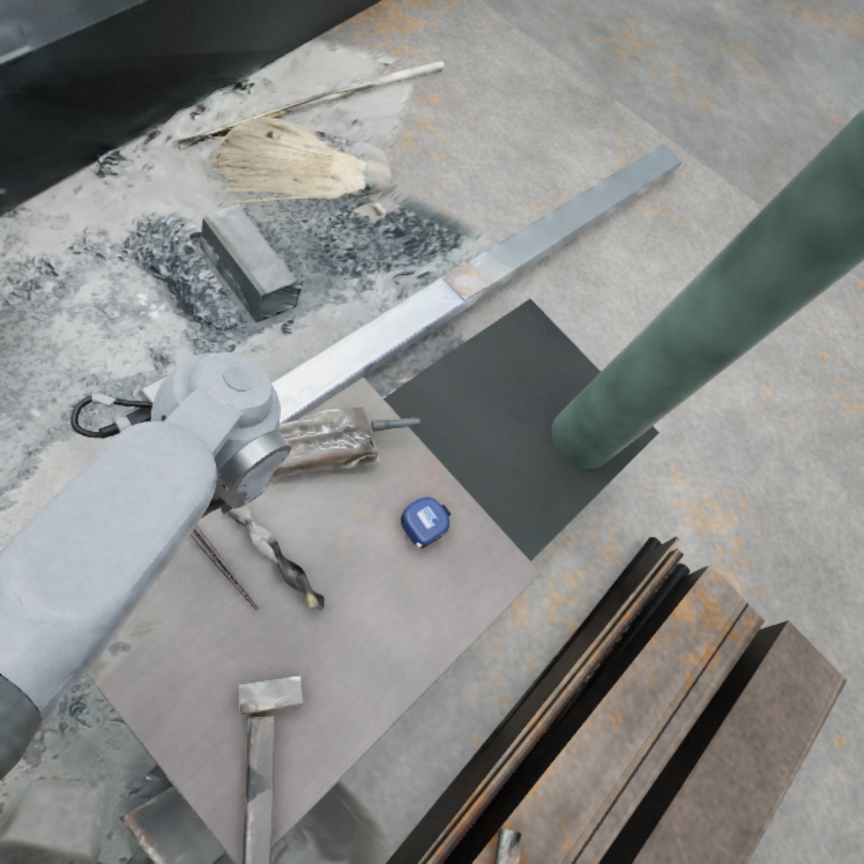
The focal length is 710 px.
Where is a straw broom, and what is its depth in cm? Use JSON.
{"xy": [332, 173], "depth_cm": 151.1}
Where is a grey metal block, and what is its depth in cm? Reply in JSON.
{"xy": [235, 226], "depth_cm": 130.4}
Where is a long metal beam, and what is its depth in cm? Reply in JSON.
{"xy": [373, 344], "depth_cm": 132.2}
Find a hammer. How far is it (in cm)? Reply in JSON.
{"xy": [255, 847], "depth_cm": 74.8}
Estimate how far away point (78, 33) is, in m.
1.145
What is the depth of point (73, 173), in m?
1.340
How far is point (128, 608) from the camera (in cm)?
39.7
